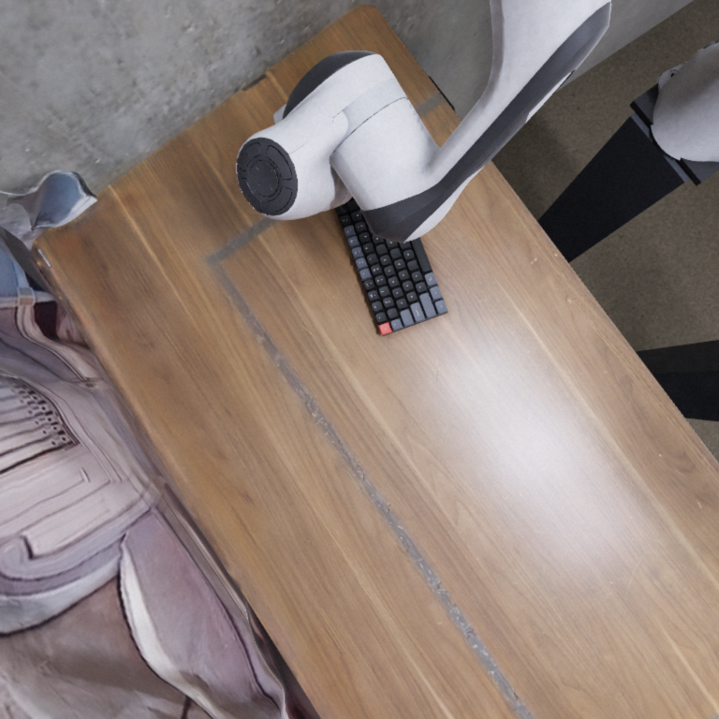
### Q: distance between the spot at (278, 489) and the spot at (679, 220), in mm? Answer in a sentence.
As the crow flies, the spot at (278, 489) to the spot at (679, 220) is 1668 millimeters.

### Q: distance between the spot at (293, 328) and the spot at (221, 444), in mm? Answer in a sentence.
As the crow flies, the spot at (293, 328) to the spot at (221, 444) is 229 millimeters.

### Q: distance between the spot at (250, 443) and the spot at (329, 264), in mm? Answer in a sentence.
As the crow flies, the spot at (250, 443) to the spot at (329, 264) is 327 millimeters.

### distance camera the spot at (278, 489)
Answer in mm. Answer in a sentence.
The distance between the lens and the spot at (278, 489) is 709 millimeters.

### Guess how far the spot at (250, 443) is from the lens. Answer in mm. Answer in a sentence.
The spot at (250, 443) appears at a camera distance of 718 millimeters.

